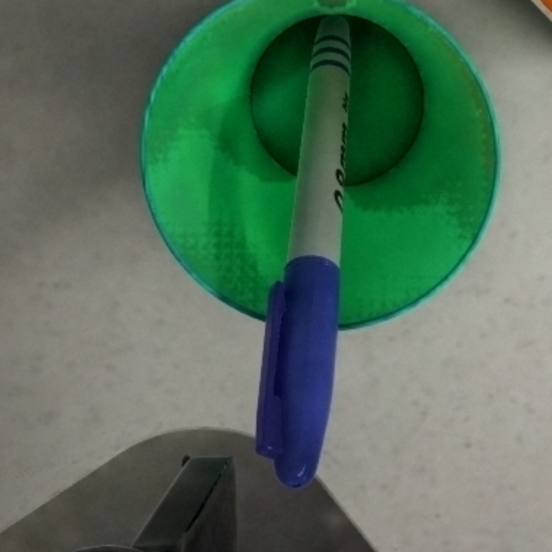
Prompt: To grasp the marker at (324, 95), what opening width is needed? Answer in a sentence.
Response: The real width of the marker at (324, 95) is roughly 0.011 meters.

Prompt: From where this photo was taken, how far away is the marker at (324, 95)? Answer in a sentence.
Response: Seen from the camera, the marker at (324, 95) lies at a depth of 0.272 meters.

